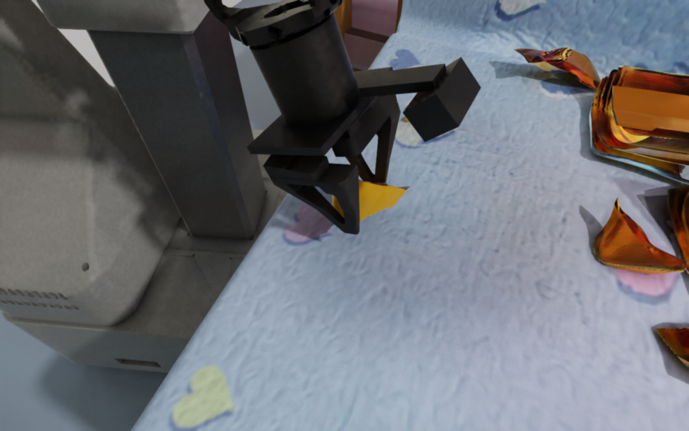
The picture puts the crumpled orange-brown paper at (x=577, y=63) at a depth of 49.7 cm.
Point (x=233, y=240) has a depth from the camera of 70.3 cm.
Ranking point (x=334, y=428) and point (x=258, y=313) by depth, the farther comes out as point (x=258, y=313).
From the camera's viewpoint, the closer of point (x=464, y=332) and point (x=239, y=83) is point (x=464, y=332).
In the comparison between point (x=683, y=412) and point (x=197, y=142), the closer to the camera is point (x=683, y=412).
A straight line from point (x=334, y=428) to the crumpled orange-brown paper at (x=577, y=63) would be 51.0 cm long.
